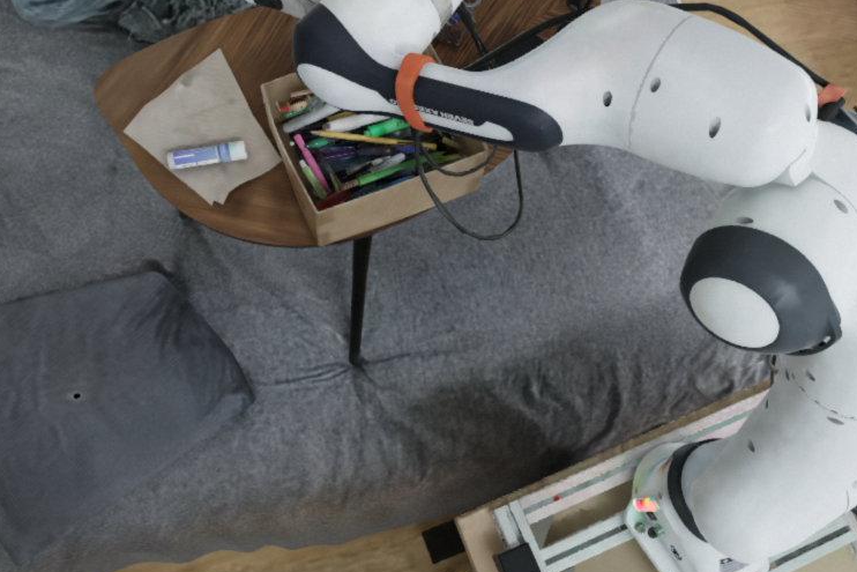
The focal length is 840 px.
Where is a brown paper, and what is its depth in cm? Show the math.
Pixel: (173, 114)
Endpoints: (164, 166), (248, 106)
Size in pixels = sqrt((248 - 164)**2 + (166 - 106)**2) = 103 px
Physical size ~ 14.2 cm
Depth = focal length * physical size / size in pixels = 840 * 14.2 / 103 = 115.8 cm
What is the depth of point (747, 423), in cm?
81.6
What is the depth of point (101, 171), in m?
1.60
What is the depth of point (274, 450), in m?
1.49
